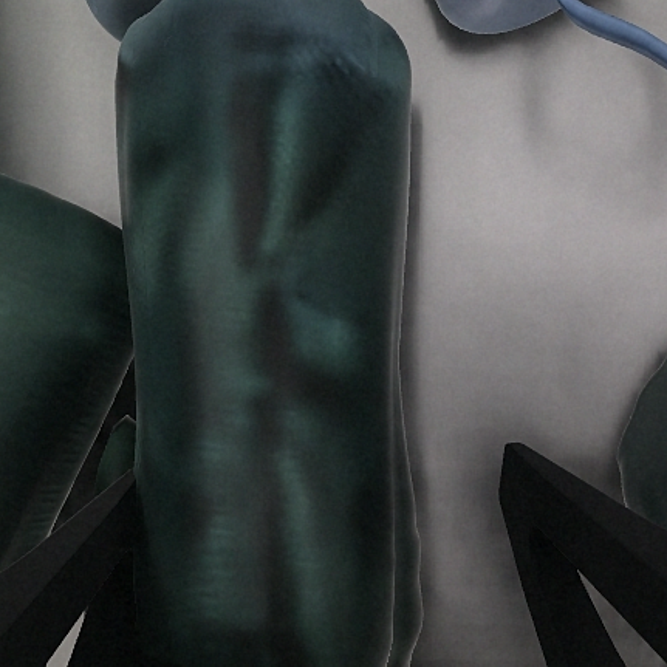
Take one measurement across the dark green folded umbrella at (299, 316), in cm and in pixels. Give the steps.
True size ≈ 4.8 cm
Edge pixels: (131, 320), (400, 314)
Apparent size = √((400 - 131)² + (320 - 314)²) = 269 px
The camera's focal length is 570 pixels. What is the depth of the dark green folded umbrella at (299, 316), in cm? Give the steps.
Distance from the camera = focal length × true size / apparent size = 570 × 4.8 / 269 = 10.2 cm
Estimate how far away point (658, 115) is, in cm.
14.3
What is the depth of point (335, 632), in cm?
8.6
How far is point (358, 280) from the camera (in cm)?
9.8
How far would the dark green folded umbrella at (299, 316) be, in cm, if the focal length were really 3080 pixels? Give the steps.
Distance from the camera = focal length × true size / apparent size = 3080 × 4.8 / 269 = 55.0 cm
